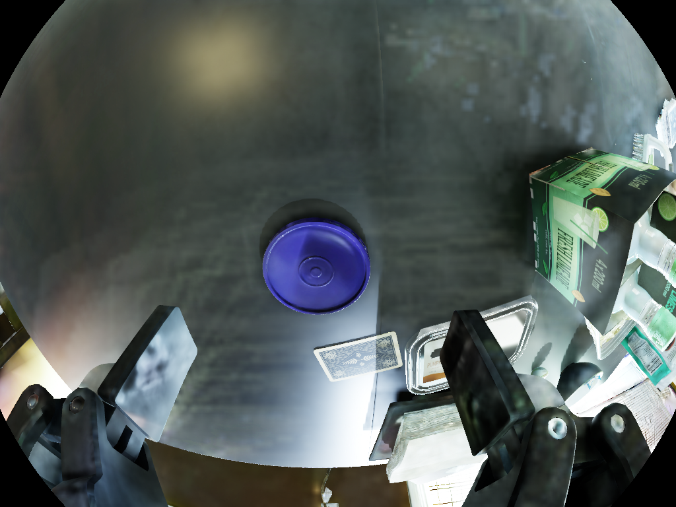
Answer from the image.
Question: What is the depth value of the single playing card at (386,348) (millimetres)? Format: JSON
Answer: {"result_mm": 258}

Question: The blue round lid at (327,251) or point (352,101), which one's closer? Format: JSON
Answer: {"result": "point (352,101)"}

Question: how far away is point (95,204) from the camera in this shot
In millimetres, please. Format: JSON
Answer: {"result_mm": 176}

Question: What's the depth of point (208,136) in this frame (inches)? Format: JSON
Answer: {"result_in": 6.3}

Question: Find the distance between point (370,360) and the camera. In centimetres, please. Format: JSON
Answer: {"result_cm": 26.7}

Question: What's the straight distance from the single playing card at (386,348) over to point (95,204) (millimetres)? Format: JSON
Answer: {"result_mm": 347}

